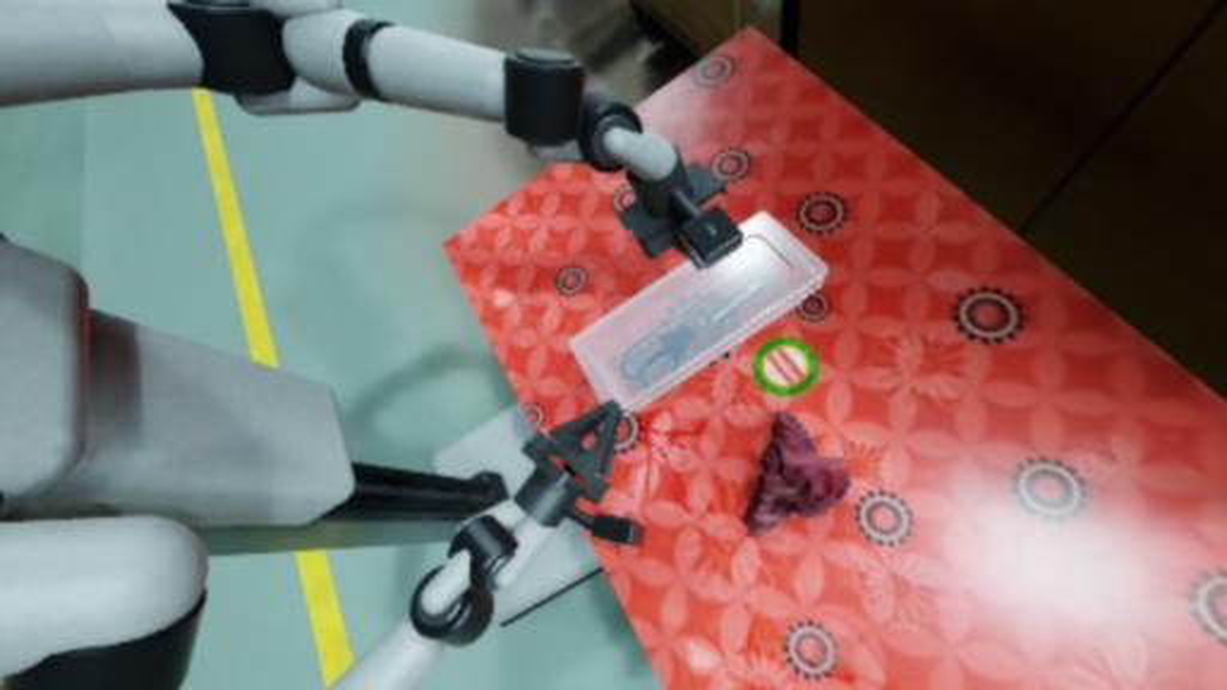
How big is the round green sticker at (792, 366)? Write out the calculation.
Actual size ≈ 7.6 cm
Edge pixels: (752, 366), (818, 366)
Size in pixels = 818 − 752 = 66 px
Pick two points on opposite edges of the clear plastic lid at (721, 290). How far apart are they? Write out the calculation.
Actual size ≈ 28.4 cm
Edge pixels: (589, 379), (797, 240)
Size in pixels = √((797 − 589)² + (379 − 240)²) = 250 px
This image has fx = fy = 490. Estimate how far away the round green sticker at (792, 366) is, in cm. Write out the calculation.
Distance from the camera = focal length × actual size ÷ size in pixels = 490 × 7.6 ÷ 66 = 56.4 cm
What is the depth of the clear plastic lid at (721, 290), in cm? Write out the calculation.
Distance from the camera = focal length × actual size ÷ size in pixels = 490 × 28.4 ÷ 250 = 55.7 cm
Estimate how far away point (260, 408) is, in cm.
52.1
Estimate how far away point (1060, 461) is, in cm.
48.7
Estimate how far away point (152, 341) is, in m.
0.451
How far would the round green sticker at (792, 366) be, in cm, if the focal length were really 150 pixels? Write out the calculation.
Distance from the camera = focal length × actual size ÷ size in pixels = 150 × 7.6 ÷ 66 = 17.3 cm
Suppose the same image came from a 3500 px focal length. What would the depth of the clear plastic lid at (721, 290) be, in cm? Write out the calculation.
Distance from the camera = focal length × actual size ÷ size in pixels = 3500 × 28.4 ÷ 250 = 397.6 cm
